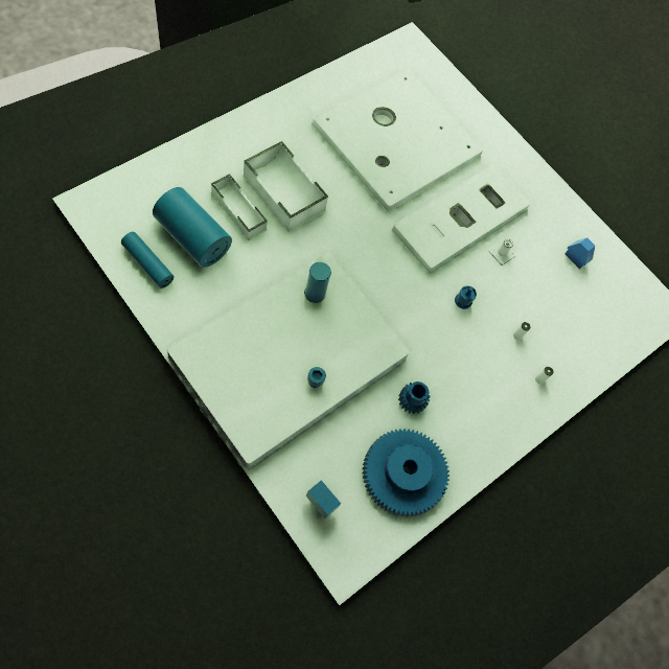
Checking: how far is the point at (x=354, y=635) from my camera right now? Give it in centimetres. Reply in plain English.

Looks like 49 centimeters.

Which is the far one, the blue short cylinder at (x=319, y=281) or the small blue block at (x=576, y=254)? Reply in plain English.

The small blue block is the farther one.

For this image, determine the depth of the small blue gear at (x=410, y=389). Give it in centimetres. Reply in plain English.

The small blue gear at (x=410, y=389) sits about 54 centimeters away.

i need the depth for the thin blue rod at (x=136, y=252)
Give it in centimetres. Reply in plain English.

56 centimeters from the camera.

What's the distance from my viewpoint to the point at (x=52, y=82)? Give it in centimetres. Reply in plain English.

Somewhere near 132 centimeters.

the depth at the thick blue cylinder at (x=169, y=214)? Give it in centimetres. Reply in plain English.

Somewhere near 56 centimeters.

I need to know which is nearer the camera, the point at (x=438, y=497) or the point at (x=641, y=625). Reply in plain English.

That's the point at (x=438, y=497).

